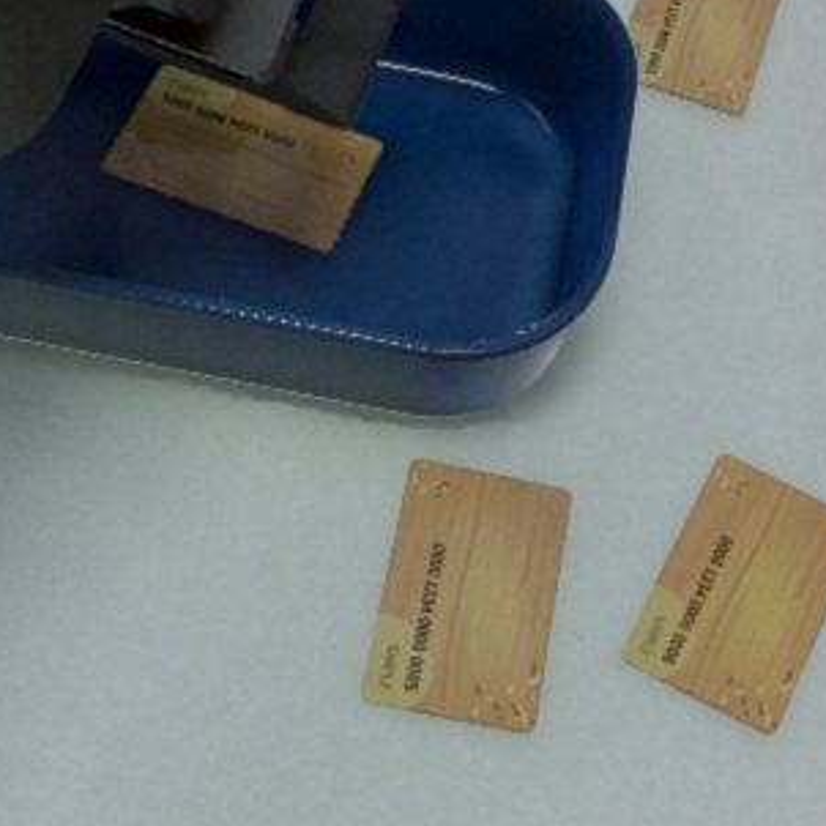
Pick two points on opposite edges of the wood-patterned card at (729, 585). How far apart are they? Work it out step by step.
Real size ≈ 5.5 cm
Edge pixels: (669, 555), (820, 631)
Size in the image = √((820 - 669)² + (631 - 555)²) = 169 px
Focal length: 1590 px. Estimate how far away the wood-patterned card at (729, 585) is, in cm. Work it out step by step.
Depth = focal length × real size / size in the image = 1590 × 5.5 / 169 = 51.7 cm
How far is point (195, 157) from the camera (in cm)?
56.8
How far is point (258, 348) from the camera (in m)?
0.50
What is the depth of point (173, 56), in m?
0.44
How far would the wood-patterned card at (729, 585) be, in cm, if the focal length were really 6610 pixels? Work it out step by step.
Depth = focal length × real size / size in the image = 6610 × 5.5 / 169 = 215.1 cm
